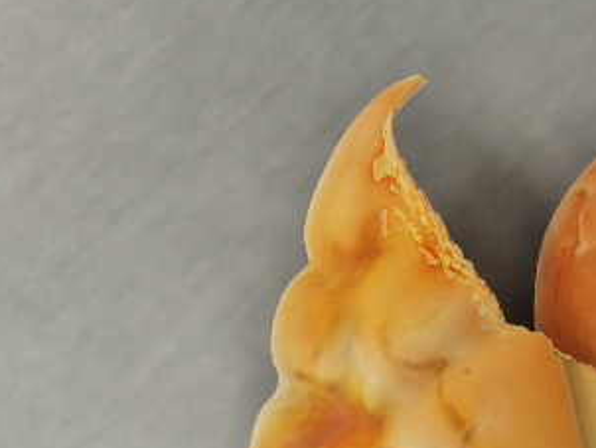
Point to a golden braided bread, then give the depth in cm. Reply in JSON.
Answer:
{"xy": [413, 411], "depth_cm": 19.6}

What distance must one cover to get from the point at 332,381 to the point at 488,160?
71 mm

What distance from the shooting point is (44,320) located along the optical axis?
0.847 ft

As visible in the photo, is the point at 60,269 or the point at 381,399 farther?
the point at 60,269

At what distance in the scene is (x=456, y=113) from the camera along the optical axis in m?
0.258

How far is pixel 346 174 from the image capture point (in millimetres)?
222

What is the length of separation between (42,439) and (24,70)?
86mm

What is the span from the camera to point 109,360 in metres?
0.252

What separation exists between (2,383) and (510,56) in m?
0.127

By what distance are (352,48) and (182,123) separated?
0.133 ft

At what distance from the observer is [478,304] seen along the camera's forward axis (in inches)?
7.94

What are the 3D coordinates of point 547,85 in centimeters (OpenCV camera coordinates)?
(5.3, -2.9, 25.7)

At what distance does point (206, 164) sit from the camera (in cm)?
26.5

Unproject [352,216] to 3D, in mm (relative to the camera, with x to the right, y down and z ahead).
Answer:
(10, -1, 216)

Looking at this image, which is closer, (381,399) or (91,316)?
(381,399)

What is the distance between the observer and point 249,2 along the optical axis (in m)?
0.278

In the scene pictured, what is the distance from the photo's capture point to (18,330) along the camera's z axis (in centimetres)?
25.8
